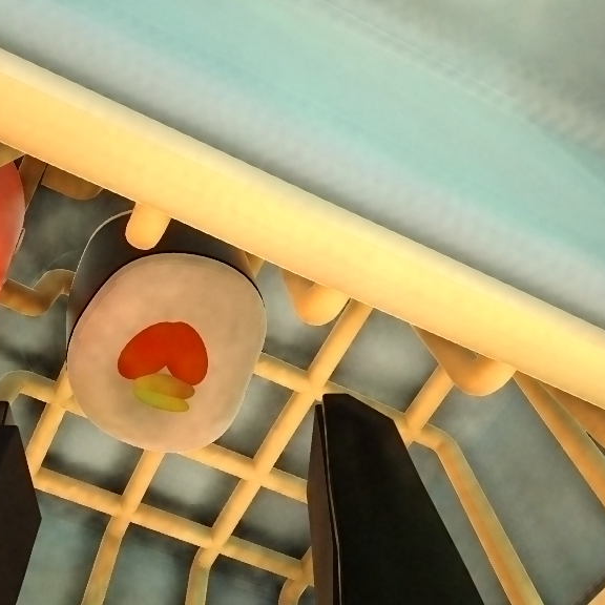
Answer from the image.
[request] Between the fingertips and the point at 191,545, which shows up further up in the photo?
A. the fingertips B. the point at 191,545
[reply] A. the fingertips
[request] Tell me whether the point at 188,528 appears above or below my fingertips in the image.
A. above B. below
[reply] B. below
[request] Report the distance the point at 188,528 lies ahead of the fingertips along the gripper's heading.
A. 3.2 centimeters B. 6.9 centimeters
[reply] A. 3.2 centimeters
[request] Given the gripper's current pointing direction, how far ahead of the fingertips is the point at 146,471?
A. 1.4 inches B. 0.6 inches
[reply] A. 1.4 inches
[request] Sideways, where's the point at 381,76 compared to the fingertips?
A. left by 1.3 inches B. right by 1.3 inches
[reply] B. right by 1.3 inches
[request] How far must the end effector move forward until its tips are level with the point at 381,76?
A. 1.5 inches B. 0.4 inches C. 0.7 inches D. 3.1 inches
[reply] A. 1.5 inches
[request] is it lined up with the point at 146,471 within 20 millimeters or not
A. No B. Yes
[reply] A. No
